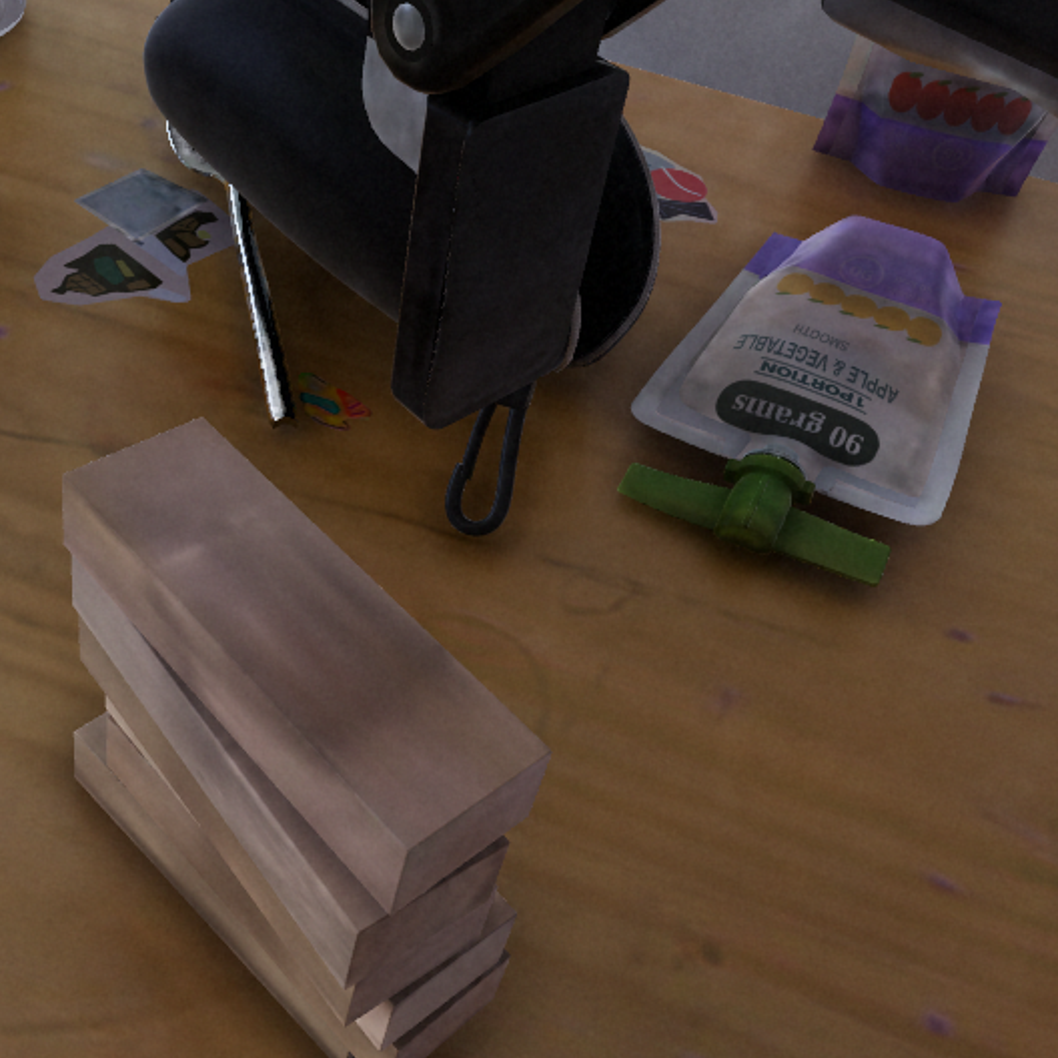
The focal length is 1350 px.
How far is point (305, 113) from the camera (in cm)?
32.7
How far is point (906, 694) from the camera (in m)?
0.305
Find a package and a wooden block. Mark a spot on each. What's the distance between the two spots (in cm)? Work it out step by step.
Package: at (802, 375), depth ≈ 35.4 cm
Wooden block: at (411, 766), depth ≈ 16.3 cm
Gap in the image plane ≈ 12.5 cm
Depth gap = 35.4 − 16.3 = 19.1 cm
Straight-line distance = √(gap in the image plane² + depth gap²) = √(12.5² + 19.1²) = 22.8 cm
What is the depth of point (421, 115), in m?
0.129
